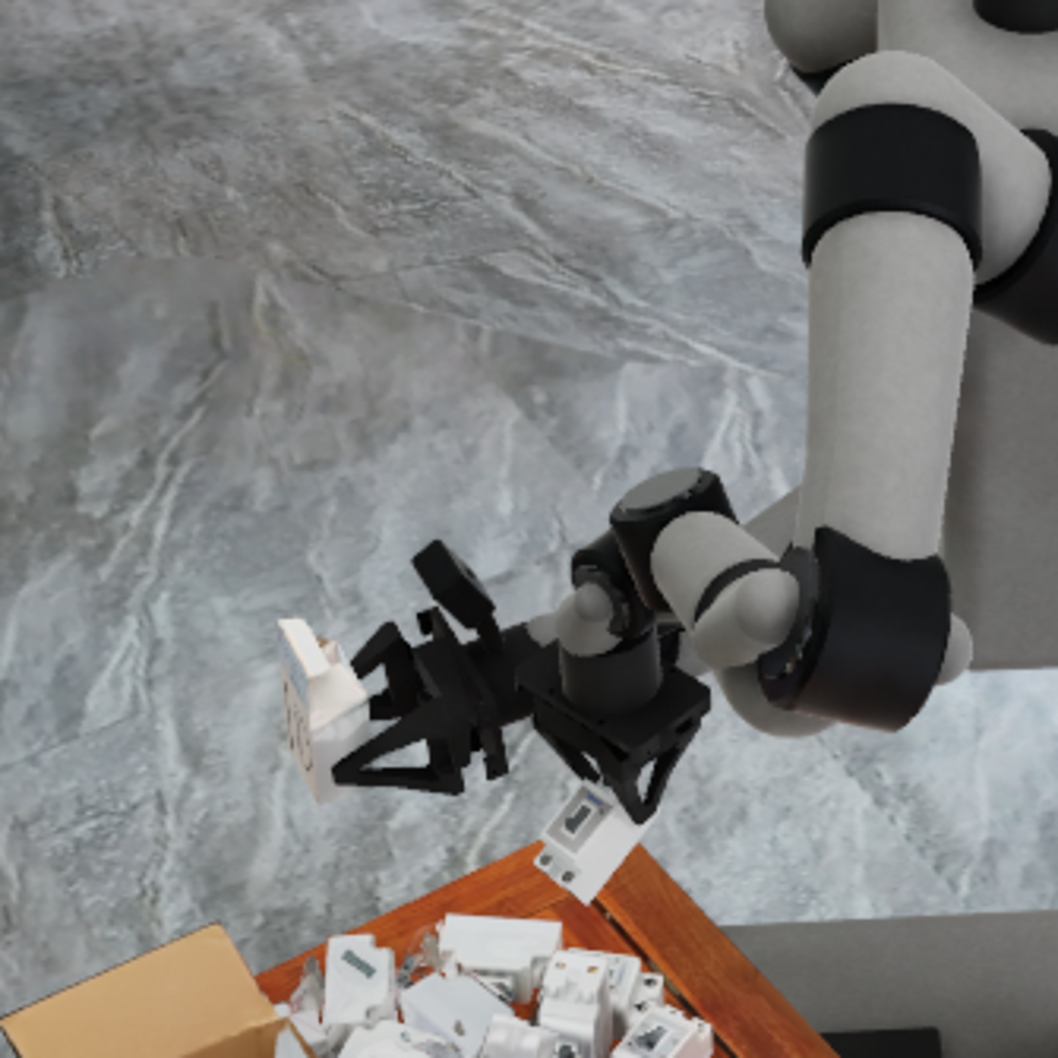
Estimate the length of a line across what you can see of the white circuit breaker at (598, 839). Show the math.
Real size ≈ 4.9 cm
Edge pixels: (559, 808), (623, 858)
Size in the image = √((623 − 559)² + (858 − 808)²) = 81 px
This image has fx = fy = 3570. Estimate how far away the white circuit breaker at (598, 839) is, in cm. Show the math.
Distance from the camera = focal length × real size ÷ size in the image = 3570 × 4.9 ÷ 81 = 216.0 cm
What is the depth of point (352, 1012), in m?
2.098
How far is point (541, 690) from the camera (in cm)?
204.1
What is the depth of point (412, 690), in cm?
220.9
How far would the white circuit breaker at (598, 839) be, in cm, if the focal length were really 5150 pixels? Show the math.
Distance from the camera = focal length × real size ÷ size in the image = 5150 × 4.9 ÷ 81 = 311.5 cm
